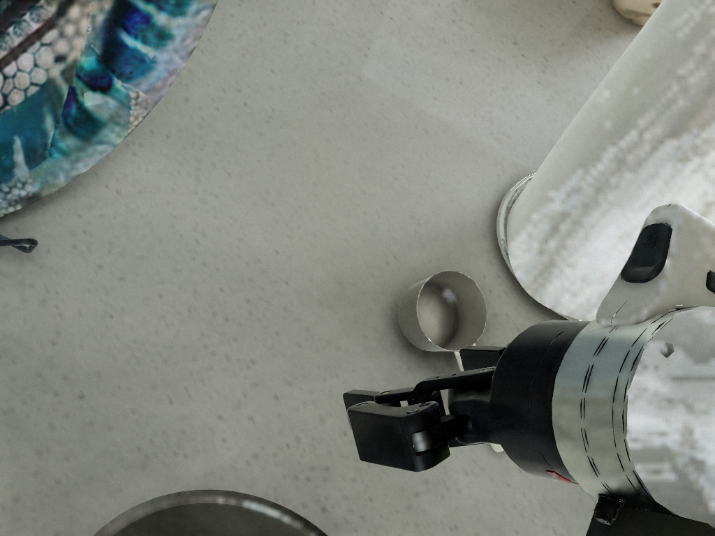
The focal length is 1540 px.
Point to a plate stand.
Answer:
[7, 241]

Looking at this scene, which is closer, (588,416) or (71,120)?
(588,416)

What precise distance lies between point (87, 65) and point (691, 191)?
390mm

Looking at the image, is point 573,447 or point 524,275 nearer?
point 573,447

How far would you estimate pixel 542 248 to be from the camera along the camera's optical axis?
3.424 feet

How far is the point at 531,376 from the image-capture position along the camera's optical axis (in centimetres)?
68.2

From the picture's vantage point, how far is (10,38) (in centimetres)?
94.6

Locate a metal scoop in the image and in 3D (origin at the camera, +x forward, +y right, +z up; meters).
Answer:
[446, 299], at (1.040, 0.060, -0.021)

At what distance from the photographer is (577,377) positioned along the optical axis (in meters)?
0.65

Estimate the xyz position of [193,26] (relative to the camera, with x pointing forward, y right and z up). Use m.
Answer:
(1.001, -0.107, 0.157)

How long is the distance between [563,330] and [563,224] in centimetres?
33.8

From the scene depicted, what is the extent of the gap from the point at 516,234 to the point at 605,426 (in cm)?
45.7

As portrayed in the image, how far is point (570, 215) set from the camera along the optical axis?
3.326 feet

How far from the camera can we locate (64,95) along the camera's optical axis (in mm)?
984

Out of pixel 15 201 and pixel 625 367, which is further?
pixel 15 201

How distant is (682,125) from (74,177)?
15.26 inches

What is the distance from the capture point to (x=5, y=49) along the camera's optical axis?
947 millimetres

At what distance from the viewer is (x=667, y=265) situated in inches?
25.70

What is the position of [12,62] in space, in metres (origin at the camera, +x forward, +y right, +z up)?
(0.954, -0.214, 0.127)
